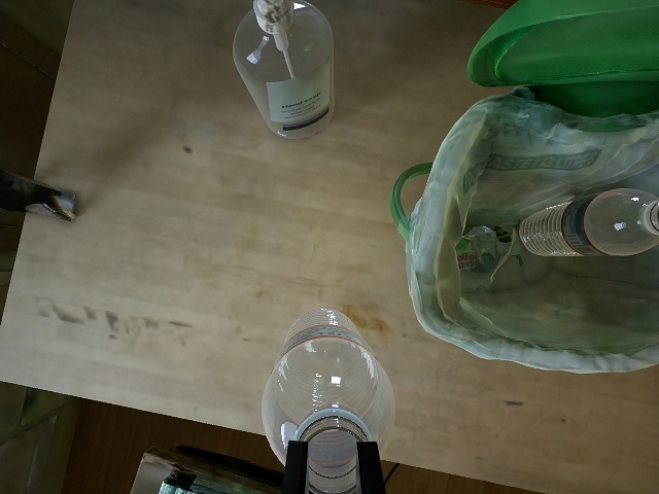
point (602, 416) range from camera	20.0 inches
the pump soap bottle seen at (306, 82) compared to the crumpled plastic packaging seen at (470, 252), nearer	the pump soap bottle
point (20, 53) z distance from camera	33.9 inches
camera depth of the open water bottle seen at (566, 224)	15.6 inches
point (209, 364) depth from viewpoint	20.2 inches
distance between point (209, 364) and the crumpled plastic packaging seen at (470, 252)	14.2 inches
